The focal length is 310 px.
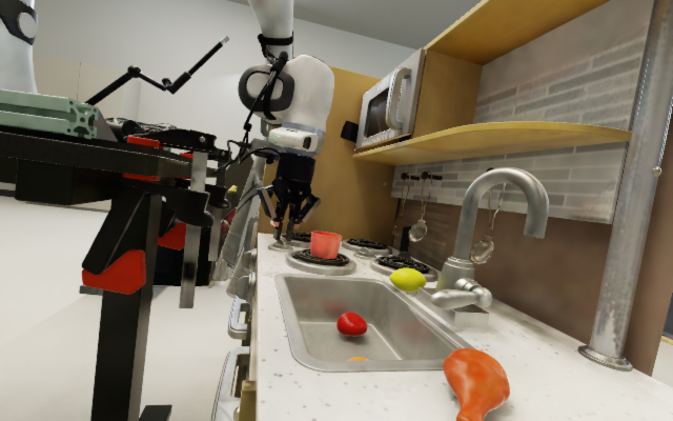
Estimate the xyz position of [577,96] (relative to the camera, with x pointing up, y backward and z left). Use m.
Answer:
(0.144, -0.387, -0.304)

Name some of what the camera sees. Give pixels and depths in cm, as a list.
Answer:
- yellow lemon (398, 279): 46.2 cm
- reddish-orange drumstick (481, 381): 21.2 cm
- tap spout (501, 176): 36.2 cm
- tap lever (476, 291): 36.0 cm
- microwave door (392, 108): 55.6 cm

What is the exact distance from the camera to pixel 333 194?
2.778 feet

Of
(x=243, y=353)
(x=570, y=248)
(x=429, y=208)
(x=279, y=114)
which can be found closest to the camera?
(x=570, y=248)

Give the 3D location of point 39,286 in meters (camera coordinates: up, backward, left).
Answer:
(-0.392, -1.578, 1.527)

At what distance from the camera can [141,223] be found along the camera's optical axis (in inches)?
19.61

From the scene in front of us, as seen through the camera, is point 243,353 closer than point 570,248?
No

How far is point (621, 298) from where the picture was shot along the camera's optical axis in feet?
1.035

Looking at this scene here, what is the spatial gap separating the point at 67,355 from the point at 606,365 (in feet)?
4.862

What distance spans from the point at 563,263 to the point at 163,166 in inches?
19.42

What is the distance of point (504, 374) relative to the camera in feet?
0.738

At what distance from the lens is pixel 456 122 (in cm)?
56.7

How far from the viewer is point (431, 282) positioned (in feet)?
1.814

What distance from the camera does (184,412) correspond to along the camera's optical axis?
0.902 m

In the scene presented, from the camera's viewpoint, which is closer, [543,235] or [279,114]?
[543,235]

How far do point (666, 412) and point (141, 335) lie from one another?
68.0cm

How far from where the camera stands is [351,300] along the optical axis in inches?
19.21

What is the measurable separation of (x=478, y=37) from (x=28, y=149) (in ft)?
1.869
